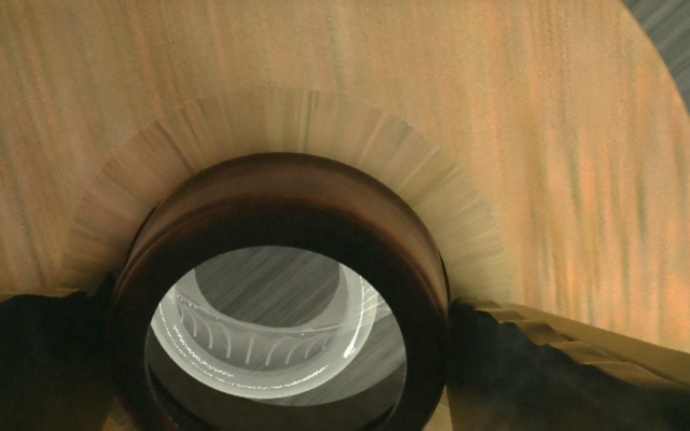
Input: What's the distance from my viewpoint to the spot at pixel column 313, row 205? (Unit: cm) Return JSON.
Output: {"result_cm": 8.2}
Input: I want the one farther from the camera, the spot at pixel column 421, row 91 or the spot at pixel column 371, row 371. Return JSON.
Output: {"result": "spot at pixel column 371, row 371"}
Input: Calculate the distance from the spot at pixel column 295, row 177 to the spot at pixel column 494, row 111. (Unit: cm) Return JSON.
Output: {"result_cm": 2.7}
